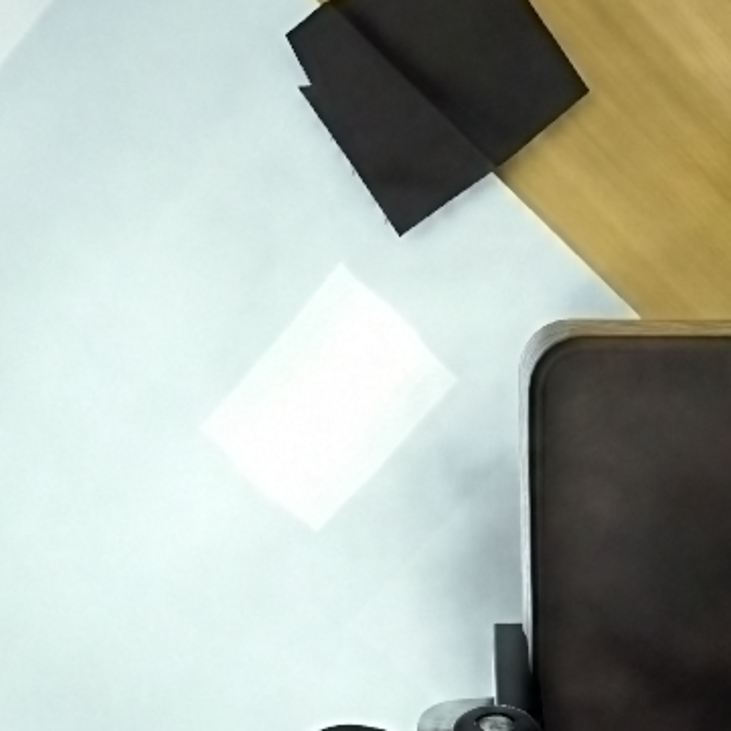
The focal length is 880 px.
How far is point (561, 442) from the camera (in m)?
0.132
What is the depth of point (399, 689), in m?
0.229
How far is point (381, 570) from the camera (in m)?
0.222
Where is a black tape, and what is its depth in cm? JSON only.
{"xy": [424, 122], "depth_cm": 19.7}
